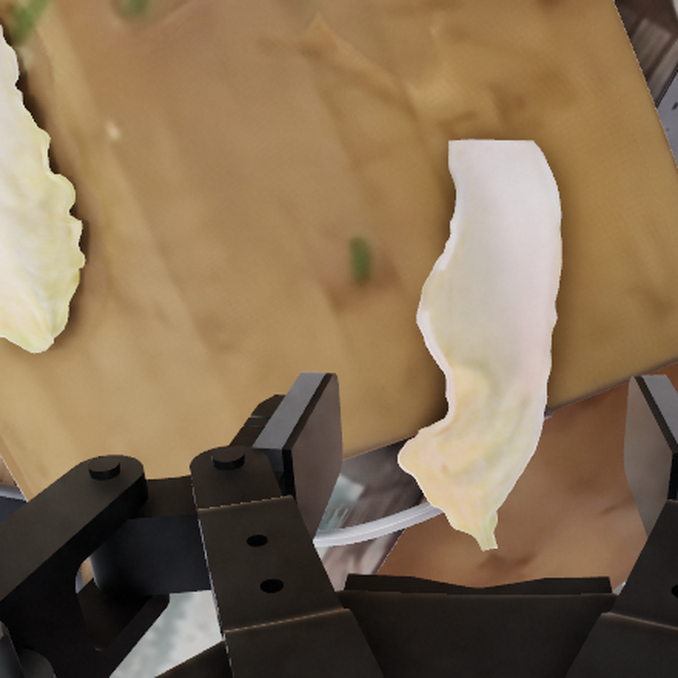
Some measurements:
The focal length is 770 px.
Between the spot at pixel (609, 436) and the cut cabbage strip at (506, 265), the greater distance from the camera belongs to the spot at pixel (609, 436).
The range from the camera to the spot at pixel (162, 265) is 9.3 in.
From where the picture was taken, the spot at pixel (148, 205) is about 9.1 in away.
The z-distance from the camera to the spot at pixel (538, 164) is 7.9 in.
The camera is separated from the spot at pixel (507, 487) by 9.3 in.
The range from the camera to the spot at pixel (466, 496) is 9.3 in.
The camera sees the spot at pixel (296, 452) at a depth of 4.9 in.
